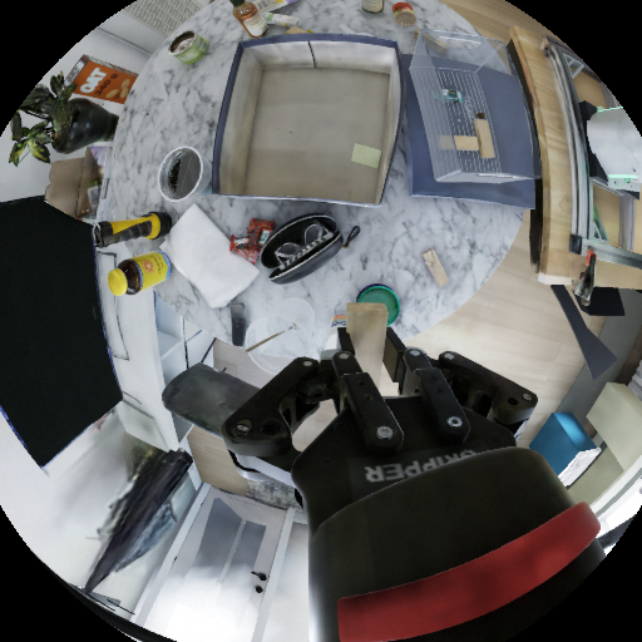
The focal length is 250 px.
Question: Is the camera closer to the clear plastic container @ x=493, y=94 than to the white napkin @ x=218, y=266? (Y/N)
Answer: Y

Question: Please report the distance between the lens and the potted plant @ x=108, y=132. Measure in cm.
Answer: 45.5 centimetres

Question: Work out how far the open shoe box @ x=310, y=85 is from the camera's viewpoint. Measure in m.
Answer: 0.348 metres

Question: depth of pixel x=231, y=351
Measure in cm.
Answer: 152.6 centimetres

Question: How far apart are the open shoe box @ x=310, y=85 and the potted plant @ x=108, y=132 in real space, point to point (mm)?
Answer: 698 millimetres

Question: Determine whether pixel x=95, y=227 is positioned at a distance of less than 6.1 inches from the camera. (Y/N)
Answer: N

